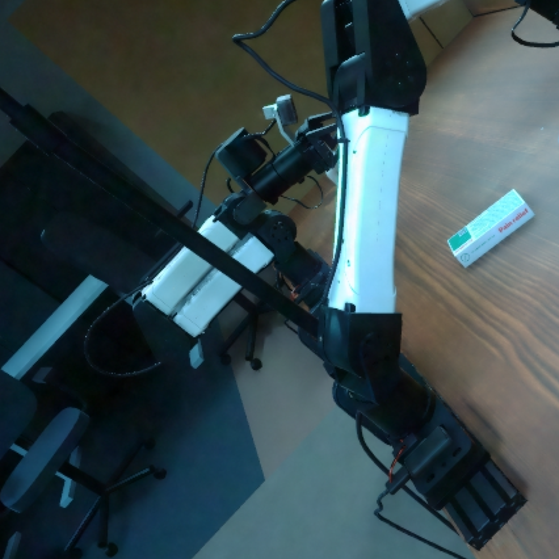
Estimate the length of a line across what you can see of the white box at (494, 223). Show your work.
Actual size ≈ 11.8 cm
Edge pixels: (454, 255), (524, 201)
Size in the image = √((524 - 454)² + (255 - 201)²) = 88 px
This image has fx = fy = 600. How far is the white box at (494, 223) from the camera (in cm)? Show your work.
Depth = focal length · actual size / size in the image = 600 · 11.8 / 88 = 80.5 cm
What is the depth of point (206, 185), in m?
1.507
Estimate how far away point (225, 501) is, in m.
2.320
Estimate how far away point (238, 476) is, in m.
2.374
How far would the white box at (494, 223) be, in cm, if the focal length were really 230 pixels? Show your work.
Depth = focal length · actual size / size in the image = 230 · 11.8 / 88 = 30.8 cm
